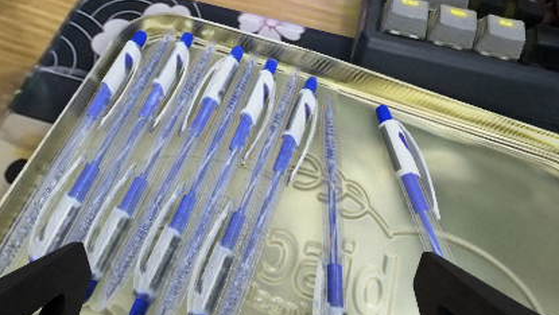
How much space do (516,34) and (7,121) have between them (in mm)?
257

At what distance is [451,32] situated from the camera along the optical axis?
189 mm

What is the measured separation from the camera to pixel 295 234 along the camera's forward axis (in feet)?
0.535

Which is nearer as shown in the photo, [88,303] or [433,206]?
[88,303]

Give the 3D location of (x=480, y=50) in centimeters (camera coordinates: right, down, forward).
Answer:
(10.1, -5.4, 19.3)

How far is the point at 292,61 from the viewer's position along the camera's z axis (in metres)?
0.199

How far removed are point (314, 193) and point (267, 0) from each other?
0.420 ft

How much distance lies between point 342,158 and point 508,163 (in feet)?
0.272

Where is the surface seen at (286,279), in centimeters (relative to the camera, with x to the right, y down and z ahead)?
(0.3, 5.2, 15.5)

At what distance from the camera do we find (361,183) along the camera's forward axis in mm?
176

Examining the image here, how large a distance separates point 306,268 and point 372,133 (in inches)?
3.00

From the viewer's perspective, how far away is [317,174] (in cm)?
17.6

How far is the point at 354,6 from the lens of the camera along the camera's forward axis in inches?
9.08

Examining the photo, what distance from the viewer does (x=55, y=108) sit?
181mm

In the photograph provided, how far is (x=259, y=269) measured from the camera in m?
0.155

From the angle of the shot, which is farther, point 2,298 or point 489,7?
point 489,7

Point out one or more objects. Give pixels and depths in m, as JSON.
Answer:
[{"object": "pen", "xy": [430, 230], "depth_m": 0.160}]

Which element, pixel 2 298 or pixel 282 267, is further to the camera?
pixel 282 267
